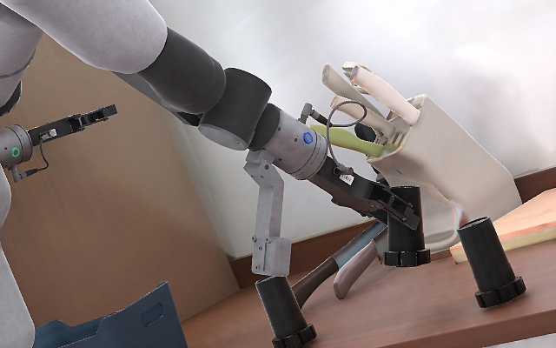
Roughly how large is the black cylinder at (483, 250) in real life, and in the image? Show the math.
Physical size ≈ 8.3 cm
Edges: (472, 221), (498, 287)
Size in the image = √((498 - 472)² + (287 - 221)²) = 71 px
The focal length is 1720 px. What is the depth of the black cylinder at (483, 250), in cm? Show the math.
Depth = focal length · physical size / size in the image = 1720 · 8.3 / 71 = 201.1 cm
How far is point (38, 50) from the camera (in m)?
2.749
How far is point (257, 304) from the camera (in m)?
2.674
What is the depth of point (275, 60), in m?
2.739
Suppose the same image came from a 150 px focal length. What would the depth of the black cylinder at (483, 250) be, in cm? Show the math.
Depth = focal length · physical size / size in the image = 150 · 8.3 / 71 = 17.5 cm
